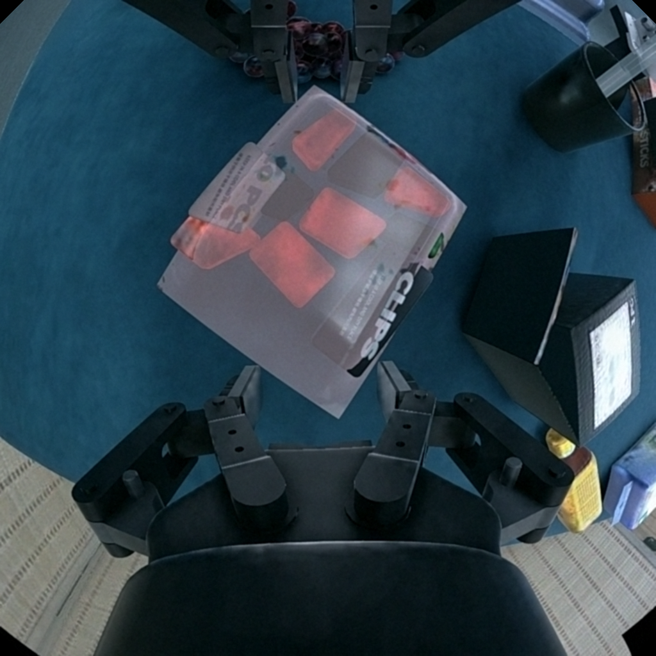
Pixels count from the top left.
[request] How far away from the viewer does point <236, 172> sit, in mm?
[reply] Close to 125 mm.
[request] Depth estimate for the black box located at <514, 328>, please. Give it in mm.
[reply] Looks like 171 mm.
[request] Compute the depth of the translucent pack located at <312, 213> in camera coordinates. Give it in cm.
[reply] 12.6 cm or so.
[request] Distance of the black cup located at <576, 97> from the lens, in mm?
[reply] 138 mm or so.
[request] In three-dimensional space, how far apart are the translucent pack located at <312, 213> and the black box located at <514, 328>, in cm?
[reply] Best guess: 14.2 cm.
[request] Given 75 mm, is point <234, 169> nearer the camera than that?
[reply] no
